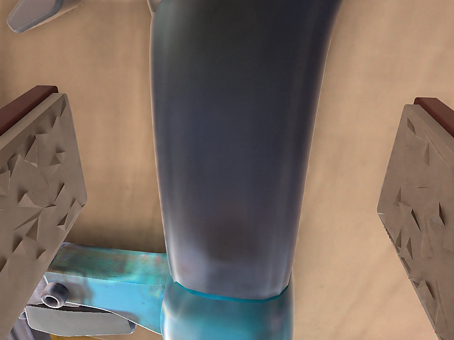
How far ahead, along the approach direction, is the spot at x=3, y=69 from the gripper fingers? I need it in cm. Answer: ~5.2 cm.
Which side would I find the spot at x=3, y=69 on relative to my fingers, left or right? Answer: Left.
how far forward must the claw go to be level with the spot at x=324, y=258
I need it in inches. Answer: ~1.9 in.
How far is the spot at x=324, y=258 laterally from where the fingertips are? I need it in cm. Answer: 3.4 cm right.
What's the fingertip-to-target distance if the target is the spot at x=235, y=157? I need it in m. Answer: ~0.010 m.
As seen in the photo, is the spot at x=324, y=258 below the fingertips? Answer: Yes.
